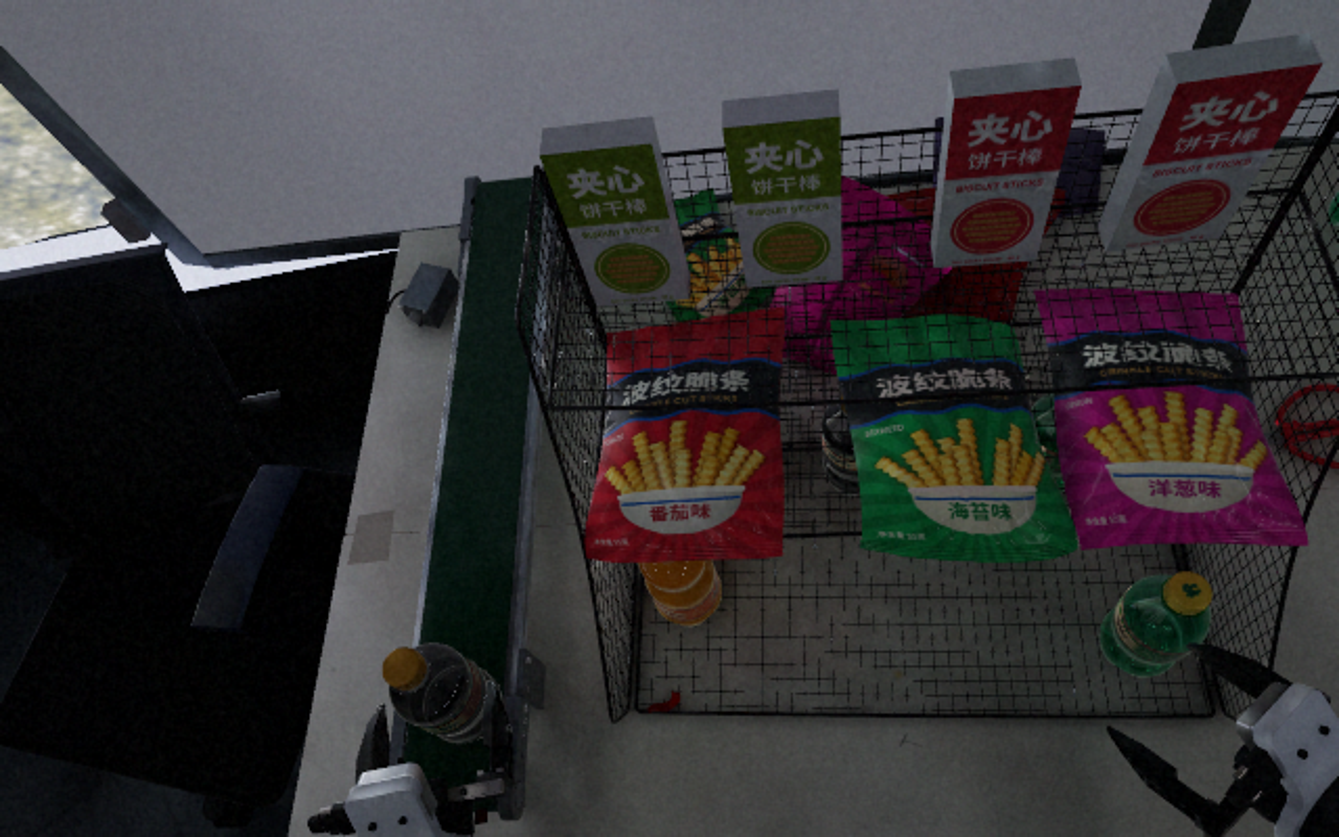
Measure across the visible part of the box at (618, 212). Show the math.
Actual span ≈ 6.6 cm
Opposite edges: (565, 225), (671, 200)
Span in the image = √((671 - 565)² + (225 - 200)²) = 109 px
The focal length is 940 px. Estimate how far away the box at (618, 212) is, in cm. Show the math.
Depth = focal length × actual span / span in the image = 940 × 6.6 / 109 = 56.9 cm
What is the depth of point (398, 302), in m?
1.12
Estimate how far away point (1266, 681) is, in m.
0.63
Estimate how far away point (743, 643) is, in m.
0.86
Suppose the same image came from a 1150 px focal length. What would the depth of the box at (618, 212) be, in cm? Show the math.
Depth = focal length × actual span / span in the image = 1150 × 6.6 / 109 = 69.6 cm
